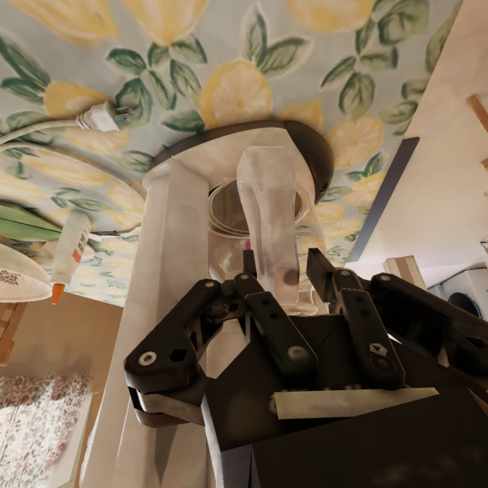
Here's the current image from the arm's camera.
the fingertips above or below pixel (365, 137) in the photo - below
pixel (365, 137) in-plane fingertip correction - 12.2 centimetres right, 9.0 centimetres up
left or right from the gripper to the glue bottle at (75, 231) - left
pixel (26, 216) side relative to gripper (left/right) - left
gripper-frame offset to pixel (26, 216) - 36.2 centimetres left, 2.1 centimetres down, 21.1 centimetres forward
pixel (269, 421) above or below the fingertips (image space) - below
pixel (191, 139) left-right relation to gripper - left
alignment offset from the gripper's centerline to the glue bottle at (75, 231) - 28.3 centimetres left, 4.1 centimetres down
